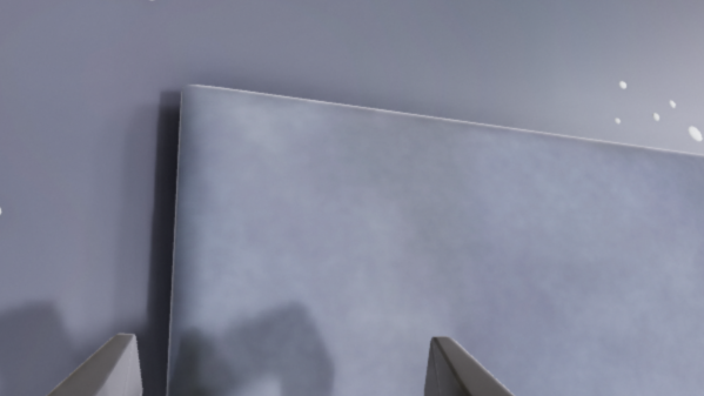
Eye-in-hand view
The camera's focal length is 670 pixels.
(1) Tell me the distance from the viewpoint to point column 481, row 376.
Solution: Estimated at 92 millimeters.
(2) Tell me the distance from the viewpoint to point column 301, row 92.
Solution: Estimated at 164 millimeters.
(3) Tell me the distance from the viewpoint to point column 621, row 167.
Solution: Estimated at 180 millimeters.
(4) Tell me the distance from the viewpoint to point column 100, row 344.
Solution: Estimated at 131 millimeters.
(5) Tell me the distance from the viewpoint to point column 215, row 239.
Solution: Estimated at 129 millimeters.
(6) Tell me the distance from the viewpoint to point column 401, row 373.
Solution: Estimated at 139 millimeters.
